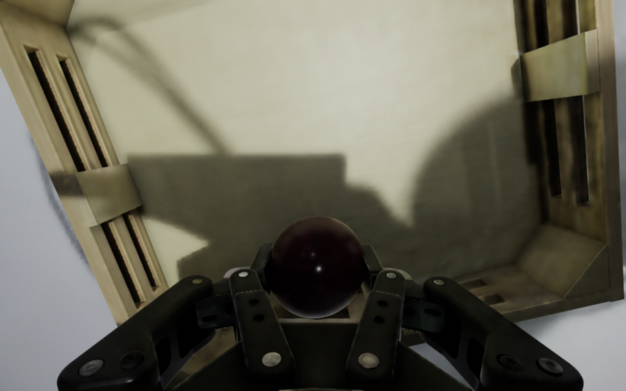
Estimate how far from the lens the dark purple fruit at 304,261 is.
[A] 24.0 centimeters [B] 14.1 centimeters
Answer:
B
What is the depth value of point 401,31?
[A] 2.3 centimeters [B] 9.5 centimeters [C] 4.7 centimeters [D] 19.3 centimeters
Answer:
D
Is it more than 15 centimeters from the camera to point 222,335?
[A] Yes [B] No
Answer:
A
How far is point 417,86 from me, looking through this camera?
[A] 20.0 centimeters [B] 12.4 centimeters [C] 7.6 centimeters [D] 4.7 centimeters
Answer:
A
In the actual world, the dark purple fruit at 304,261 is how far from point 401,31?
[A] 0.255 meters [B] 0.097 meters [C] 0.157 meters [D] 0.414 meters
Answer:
C
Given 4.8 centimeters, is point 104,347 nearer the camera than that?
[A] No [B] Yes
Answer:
A
